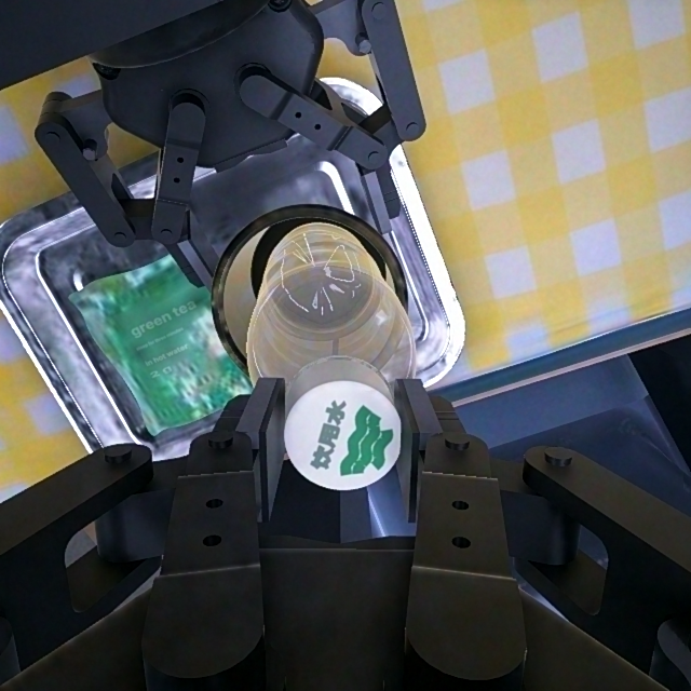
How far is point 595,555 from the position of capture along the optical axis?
16.06 inches

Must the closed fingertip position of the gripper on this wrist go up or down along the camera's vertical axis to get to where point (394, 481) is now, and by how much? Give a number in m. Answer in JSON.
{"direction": "down", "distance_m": 0.167}

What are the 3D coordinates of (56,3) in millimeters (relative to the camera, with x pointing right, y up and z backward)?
(-62, 73, -123)

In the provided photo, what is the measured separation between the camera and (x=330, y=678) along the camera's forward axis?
0.063 m

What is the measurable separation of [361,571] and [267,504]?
0.168ft

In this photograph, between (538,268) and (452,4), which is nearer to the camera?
(452,4)

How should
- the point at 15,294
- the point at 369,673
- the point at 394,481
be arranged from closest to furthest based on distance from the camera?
1. the point at 369,673
2. the point at 15,294
3. the point at 394,481

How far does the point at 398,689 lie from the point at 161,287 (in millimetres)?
318

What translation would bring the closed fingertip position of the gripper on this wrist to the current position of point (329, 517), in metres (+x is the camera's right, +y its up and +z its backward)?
(-0.012, -0.128, -0.339)

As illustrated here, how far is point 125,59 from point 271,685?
17.8 centimetres

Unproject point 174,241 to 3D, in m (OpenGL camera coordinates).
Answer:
(-0.075, 0.046, -0.252)

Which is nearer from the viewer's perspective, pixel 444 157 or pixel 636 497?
pixel 636 497

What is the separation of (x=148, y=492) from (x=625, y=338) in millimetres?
340

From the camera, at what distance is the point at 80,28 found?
0.417ft

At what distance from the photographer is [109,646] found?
67 mm

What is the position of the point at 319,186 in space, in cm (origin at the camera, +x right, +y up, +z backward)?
(-1.5, 9.3, -33.5)

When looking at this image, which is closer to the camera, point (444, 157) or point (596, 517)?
point (596, 517)

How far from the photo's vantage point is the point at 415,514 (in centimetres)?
12.7

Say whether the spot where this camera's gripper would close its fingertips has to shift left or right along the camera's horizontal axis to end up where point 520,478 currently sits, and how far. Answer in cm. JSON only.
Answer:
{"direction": "right", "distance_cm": 3.6}

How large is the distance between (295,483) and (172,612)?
519mm

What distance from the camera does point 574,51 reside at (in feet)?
1.042

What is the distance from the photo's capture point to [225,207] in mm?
338

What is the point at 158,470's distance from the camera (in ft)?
0.372

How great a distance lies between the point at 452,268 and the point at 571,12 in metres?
0.151

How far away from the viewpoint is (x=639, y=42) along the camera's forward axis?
12.46 inches

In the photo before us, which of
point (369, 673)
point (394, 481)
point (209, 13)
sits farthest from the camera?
point (394, 481)

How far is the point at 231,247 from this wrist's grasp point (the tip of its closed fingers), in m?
0.122
